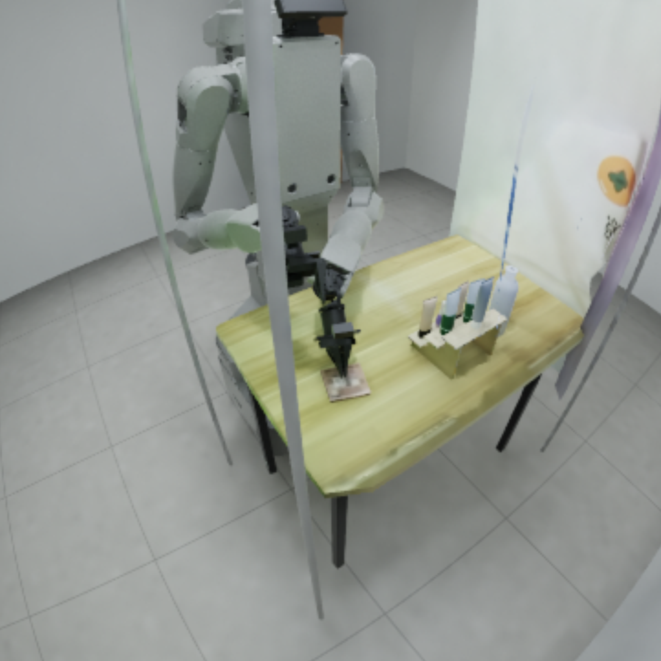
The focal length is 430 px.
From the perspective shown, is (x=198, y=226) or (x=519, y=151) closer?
(x=519, y=151)

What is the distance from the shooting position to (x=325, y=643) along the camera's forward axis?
3.759 feet

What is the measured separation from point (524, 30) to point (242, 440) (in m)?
1.833

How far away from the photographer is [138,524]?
4.776 ft

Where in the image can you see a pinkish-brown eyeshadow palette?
(357, 381)

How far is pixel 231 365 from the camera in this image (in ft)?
5.431

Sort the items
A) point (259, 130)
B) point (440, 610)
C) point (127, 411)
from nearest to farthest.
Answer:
point (259, 130)
point (440, 610)
point (127, 411)

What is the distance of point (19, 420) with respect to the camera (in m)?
1.814

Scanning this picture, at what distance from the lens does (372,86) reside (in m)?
1.100

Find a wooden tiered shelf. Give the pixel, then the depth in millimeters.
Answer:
(444,357), 1026 millimeters

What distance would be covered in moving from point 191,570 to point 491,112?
1875 millimetres

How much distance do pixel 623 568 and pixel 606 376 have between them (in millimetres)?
1096

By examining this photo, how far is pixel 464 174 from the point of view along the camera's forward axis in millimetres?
1448

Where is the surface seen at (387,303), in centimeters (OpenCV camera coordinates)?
(16.6, -8.1, 126.5)

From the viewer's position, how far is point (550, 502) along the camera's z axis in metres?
1.502

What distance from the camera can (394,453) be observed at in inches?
34.58

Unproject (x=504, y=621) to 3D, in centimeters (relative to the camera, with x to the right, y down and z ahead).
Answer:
(59.3, 98.7, 116.2)

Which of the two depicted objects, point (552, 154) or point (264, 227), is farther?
point (552, 154)

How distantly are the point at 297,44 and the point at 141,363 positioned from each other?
1.770 m
